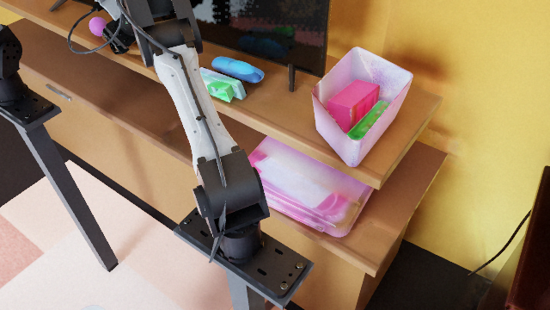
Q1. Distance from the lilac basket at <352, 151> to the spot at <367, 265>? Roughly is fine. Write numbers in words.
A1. twenty-three centimetres

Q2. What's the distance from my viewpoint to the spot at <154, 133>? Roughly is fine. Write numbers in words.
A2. one hundred six centimetres

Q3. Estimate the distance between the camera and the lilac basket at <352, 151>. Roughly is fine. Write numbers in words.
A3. seventy-two centimetres

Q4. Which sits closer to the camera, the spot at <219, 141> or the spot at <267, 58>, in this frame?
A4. the spot at <219, 141>

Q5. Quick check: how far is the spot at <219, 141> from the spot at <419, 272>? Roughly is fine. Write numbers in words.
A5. one hundred four centimetres

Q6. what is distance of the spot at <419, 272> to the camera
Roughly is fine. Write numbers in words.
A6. one hundred thirty-five centimetres

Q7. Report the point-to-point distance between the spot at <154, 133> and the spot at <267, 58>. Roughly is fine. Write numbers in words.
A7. thirty-five centimetres

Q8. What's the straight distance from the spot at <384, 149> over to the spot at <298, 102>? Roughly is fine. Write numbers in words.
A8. twenty-two centimetres

